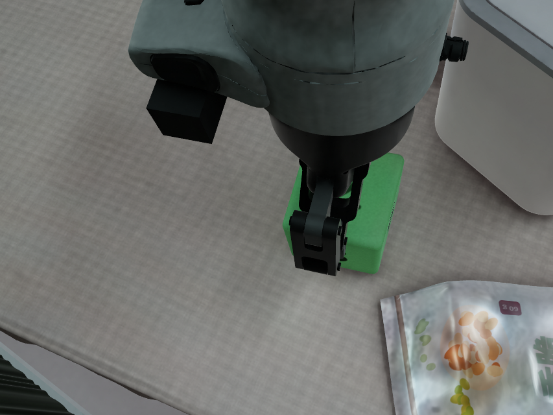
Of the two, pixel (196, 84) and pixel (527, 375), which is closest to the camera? Pixel (196, 84)
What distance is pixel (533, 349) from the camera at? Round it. 0.39 meters
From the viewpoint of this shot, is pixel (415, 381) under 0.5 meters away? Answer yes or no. Yes
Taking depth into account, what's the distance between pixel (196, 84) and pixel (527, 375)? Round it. 0.29 meters
